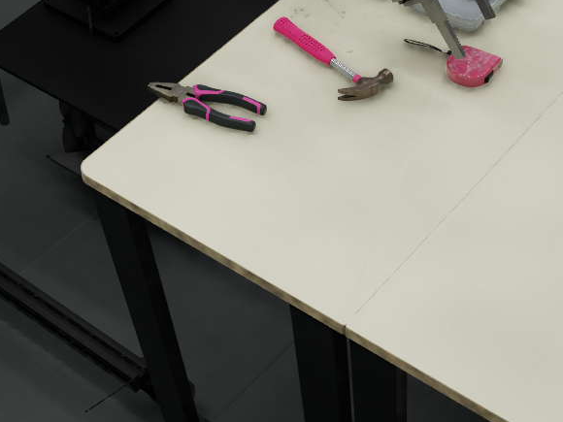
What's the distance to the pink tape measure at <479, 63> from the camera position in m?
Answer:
1.59 m.
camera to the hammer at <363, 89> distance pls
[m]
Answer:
1.56 m.
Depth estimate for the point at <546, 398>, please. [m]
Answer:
1.27 m.
